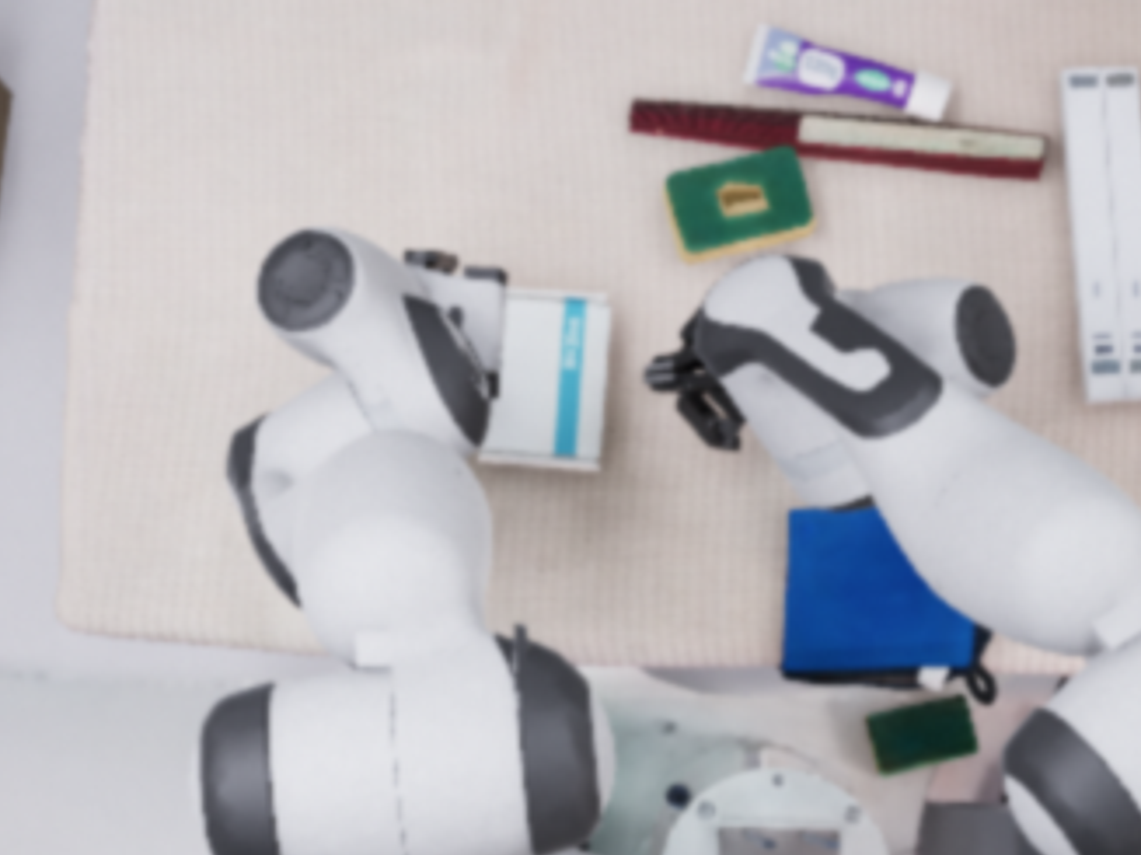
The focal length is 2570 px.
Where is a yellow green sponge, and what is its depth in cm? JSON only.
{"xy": [724, 190], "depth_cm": 203.8}
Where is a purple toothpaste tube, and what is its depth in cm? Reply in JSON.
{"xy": [828, 68], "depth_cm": 205.5}
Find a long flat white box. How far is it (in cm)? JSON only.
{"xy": [1118, 368], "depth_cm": 201.7}
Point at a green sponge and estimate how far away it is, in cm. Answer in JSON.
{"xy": [929, 724], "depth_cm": 258.4}
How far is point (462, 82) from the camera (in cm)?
207.7
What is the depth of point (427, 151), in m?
2.069
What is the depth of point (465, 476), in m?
1.437
